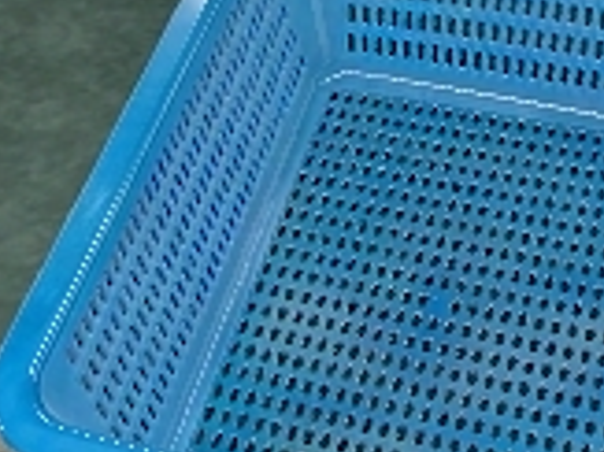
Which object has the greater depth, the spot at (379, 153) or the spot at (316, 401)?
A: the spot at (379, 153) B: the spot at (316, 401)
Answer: A
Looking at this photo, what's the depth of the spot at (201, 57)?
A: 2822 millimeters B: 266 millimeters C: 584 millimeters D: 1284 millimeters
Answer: C
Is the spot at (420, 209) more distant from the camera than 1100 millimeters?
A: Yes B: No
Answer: B
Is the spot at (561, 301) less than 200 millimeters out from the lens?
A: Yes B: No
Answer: B
